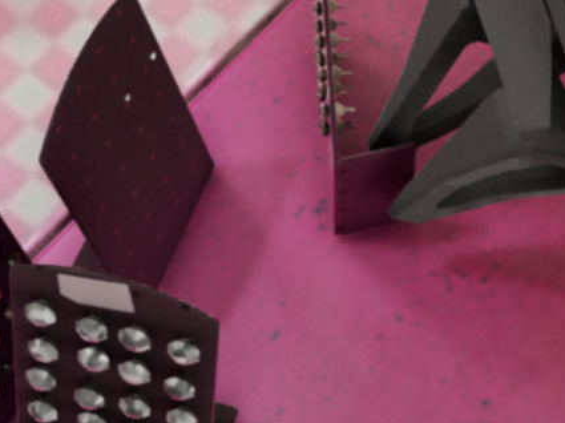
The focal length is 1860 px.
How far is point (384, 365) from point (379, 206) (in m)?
0.052

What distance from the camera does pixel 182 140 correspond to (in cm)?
60.5

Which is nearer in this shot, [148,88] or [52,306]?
[52,306]

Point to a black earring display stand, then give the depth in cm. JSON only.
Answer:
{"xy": [360, 206], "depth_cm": 60.5}

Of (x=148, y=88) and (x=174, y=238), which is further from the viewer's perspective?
(x=174, y=238)

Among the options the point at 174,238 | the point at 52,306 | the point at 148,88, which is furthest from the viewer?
the point at 174,238

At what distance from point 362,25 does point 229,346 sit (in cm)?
13.0

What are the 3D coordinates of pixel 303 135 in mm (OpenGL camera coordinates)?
(7, 26, -639)

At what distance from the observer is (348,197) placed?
0.596 meters

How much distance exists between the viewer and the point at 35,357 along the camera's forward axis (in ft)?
1.743

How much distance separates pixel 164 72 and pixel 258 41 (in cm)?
8.1

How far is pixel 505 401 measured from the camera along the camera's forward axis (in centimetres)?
59.5

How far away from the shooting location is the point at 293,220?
2.049ft

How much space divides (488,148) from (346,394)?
11.0 centimetres

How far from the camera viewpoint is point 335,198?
23.42 inches

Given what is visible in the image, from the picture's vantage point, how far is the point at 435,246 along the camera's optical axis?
2.032 feet

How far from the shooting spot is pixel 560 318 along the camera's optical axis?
607 mm

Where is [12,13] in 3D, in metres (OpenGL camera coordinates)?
(-0.096, 0.070, -0.663)
